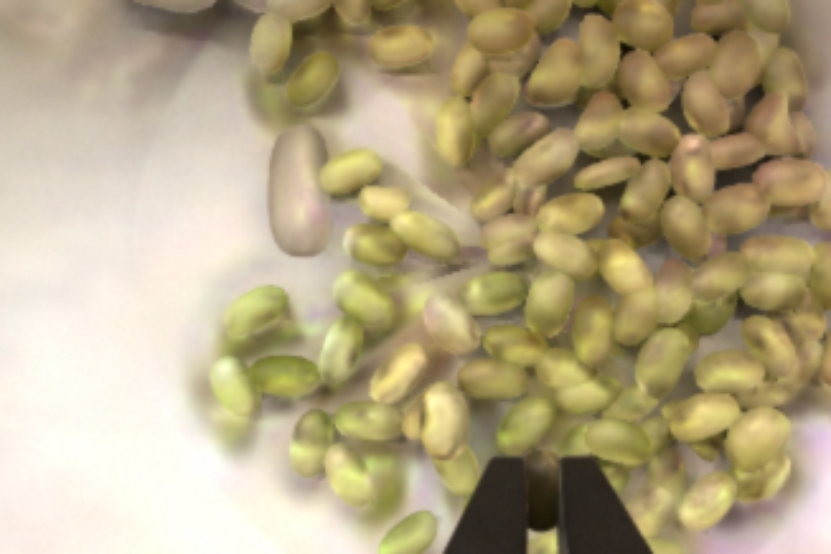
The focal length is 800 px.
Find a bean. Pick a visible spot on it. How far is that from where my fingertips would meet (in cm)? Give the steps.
Where the fingertips would meet: at (536, 484), depth ~ 9.6 cm
Bean: at (260, 313), depth ~ 13.9 cm
Forward = object depth - fingertip depth = 13.9 - 9.6 = 4.3 cm
Right of the fingertips ~ -4.7 cm
Down from the fingertips ~ -1.7 cm
Straight-line distance = sqrt(forward**2 + right**2 + down**2) = sqrt(4.3**2 + (-4.7)**2 + (-1.7)**2) = 6.6 cm
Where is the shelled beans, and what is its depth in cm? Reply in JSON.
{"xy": [593, 82], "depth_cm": 13.8}
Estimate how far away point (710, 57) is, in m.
0.14
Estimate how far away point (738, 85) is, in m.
0.14
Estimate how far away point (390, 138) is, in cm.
14.6
